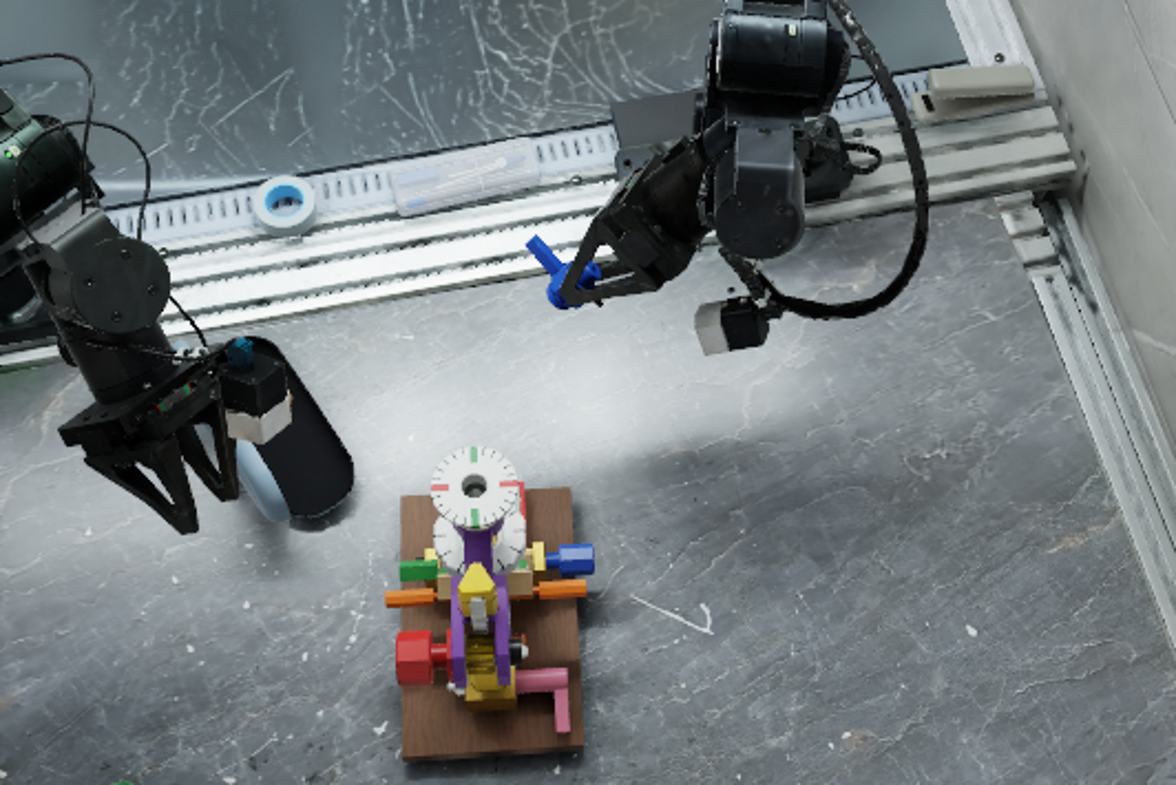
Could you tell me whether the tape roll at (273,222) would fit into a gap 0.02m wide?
No
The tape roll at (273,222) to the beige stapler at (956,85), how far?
Roughly 0.60m
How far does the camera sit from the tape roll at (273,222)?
Roughly 1.48m
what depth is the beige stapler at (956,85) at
Roughly 1.56m
